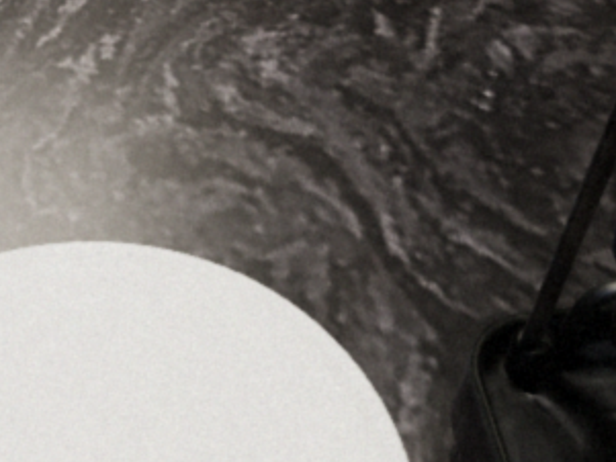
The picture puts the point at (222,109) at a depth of 42.6 cm.
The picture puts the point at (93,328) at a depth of 15.4 cm.
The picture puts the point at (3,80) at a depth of 42.7 cm.
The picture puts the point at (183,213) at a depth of 39.6 cm.
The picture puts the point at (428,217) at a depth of 40.2 cm.
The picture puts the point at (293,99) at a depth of 43.1 cm.
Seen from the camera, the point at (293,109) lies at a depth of 42.8 cm.
